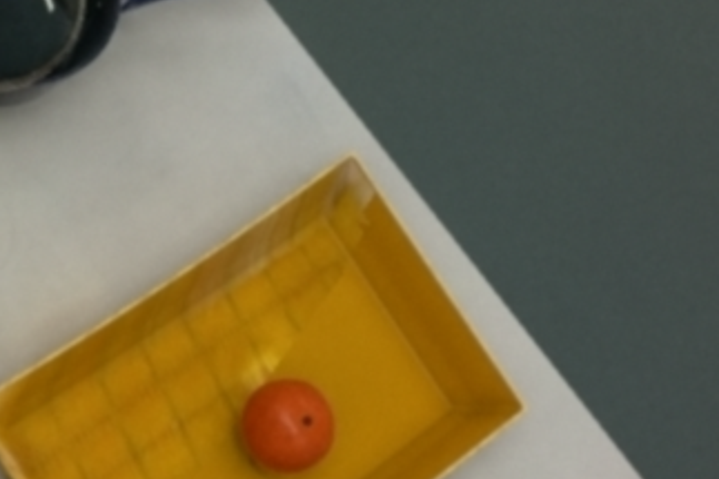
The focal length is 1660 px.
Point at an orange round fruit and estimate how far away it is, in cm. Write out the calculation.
Pixel: (294, 435)
Edges: (288, 378), (288, 474)
Size in the image = 474 - 378 = 96 px
Physical size: about 7.3 cm
Depth = focal length * physical size / size in the image = 1660 * 7.3 / 96 = 126.2 cm
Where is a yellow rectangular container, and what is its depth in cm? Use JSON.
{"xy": [123, 466], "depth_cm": 129.0}
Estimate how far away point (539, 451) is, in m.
1.411
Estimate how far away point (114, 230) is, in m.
1.354
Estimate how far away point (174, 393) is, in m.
1.322
